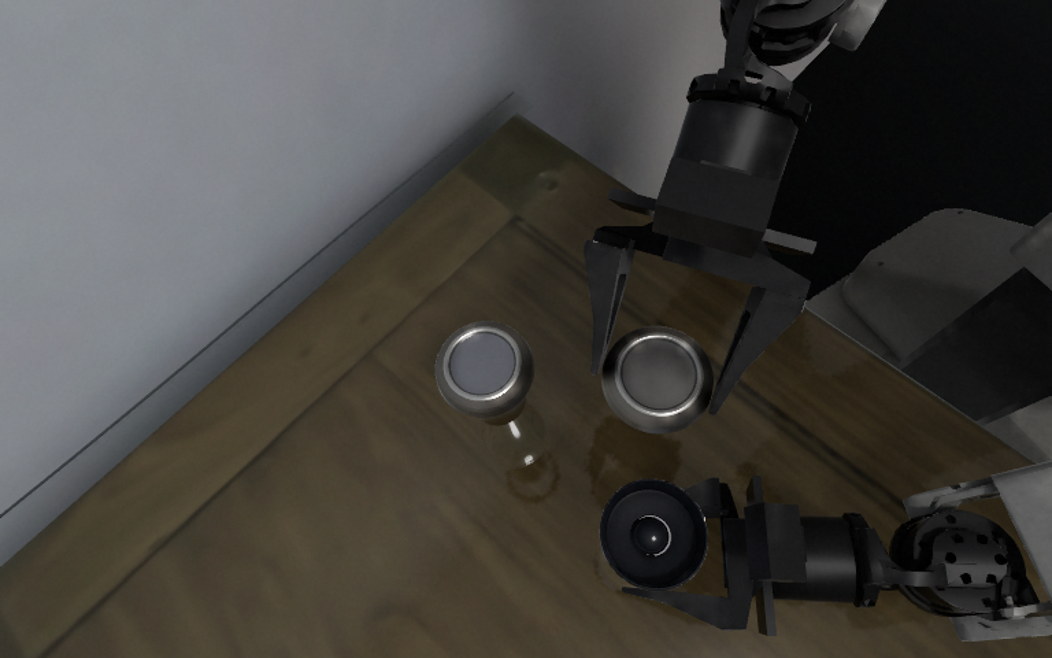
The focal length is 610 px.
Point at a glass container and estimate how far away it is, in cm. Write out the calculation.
Position in the image: (669, 533)
Edges: (652, 478), (652, 590)
Apparent size = 590 - 478 = 112 px
True size ≈ 5.9 cm
Distance = focal length * true size / apparent size = 610 * 5.9 / 112 = 32.1 cm
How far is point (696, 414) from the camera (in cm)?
34.1
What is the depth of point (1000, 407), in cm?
74.4
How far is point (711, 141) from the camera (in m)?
0.303
